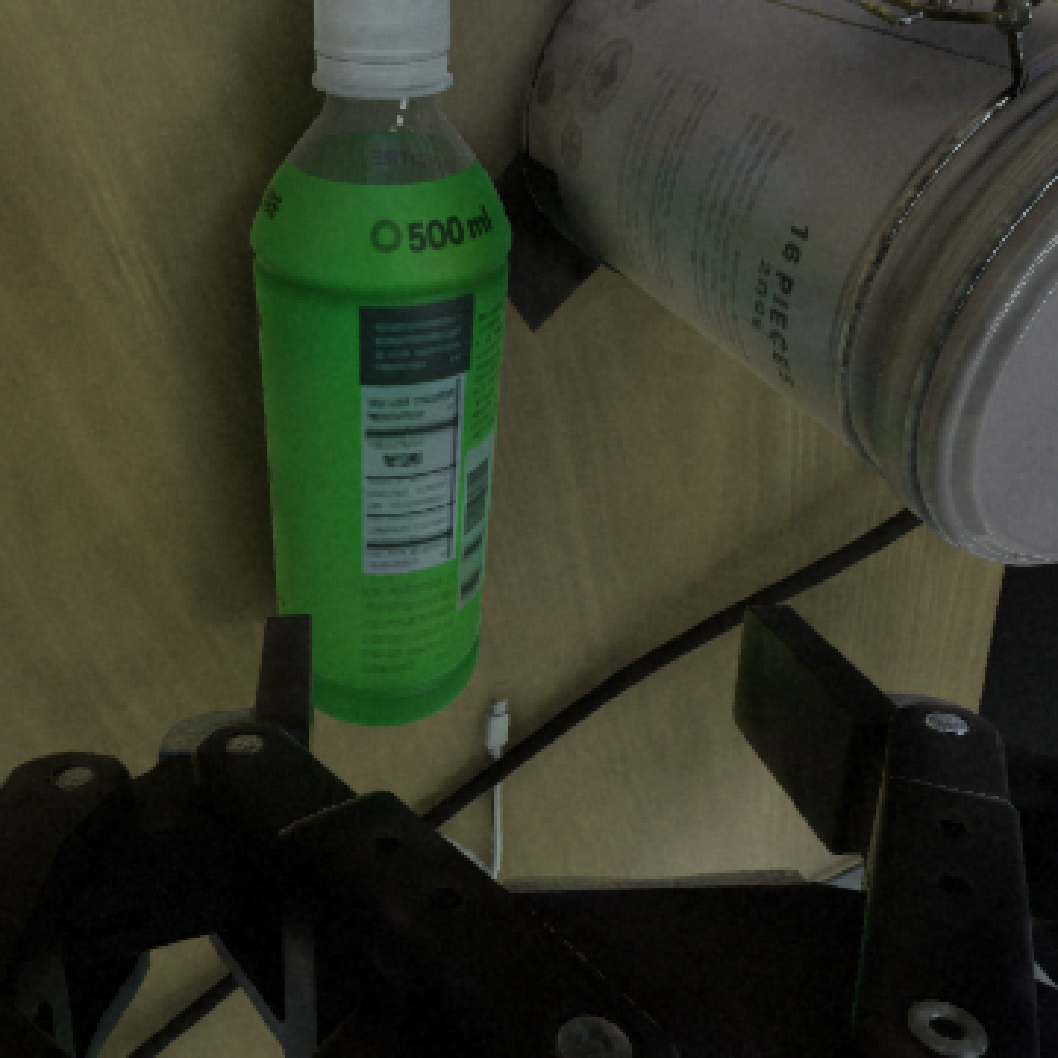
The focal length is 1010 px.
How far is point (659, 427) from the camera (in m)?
0.371
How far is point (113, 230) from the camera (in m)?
0.270
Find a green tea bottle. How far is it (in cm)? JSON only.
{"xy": [415, 289], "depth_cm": 23.3}
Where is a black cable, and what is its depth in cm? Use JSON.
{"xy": [536, 745], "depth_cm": 43.7}
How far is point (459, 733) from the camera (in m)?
0.436
